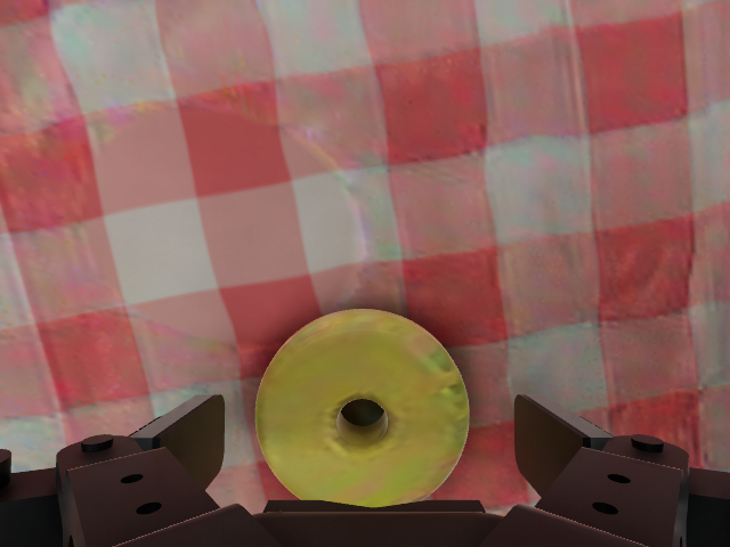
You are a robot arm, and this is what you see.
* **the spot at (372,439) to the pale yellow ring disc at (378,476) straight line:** 1.1 cm
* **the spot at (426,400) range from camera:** 12.2 cm
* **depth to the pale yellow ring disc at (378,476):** 12.6 cm
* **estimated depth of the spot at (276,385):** 12.2 cm
